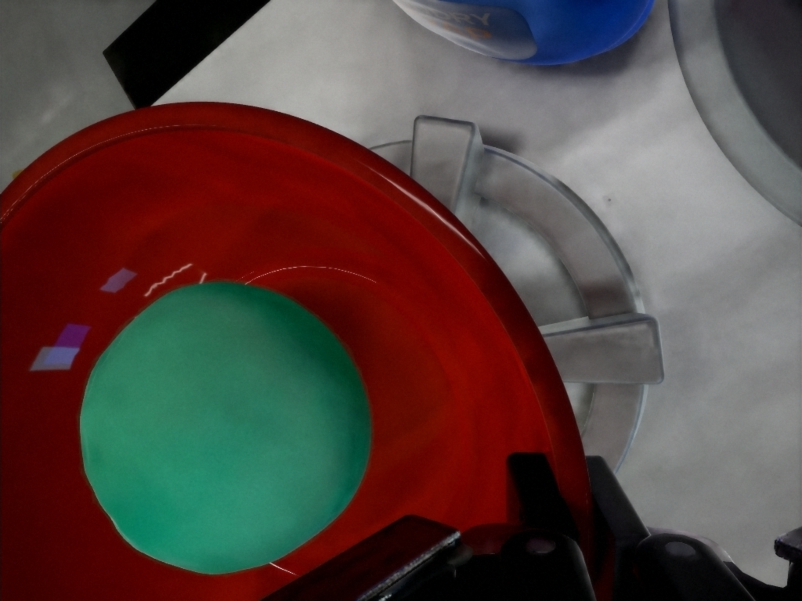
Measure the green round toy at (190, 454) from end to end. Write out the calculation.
Real size: about 6.2 cm
Edge pixels: (109, 522), (335, 333)
Size in the image = sqrt((335 - 109)^2 + (522 - 333)^2) = 295 px
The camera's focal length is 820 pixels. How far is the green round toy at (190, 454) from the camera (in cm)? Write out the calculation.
Depth = focal length * real size / size in the image = 820 * 6.2 / 295 = 17.2 cm
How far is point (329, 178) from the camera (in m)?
0.166
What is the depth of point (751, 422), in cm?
22.5
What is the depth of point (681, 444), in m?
0.233
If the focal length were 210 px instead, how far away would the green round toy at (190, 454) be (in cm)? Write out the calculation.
Depth = focal length * real size / size in the image = 210 * 6.2 / 295 = 4.4 cm
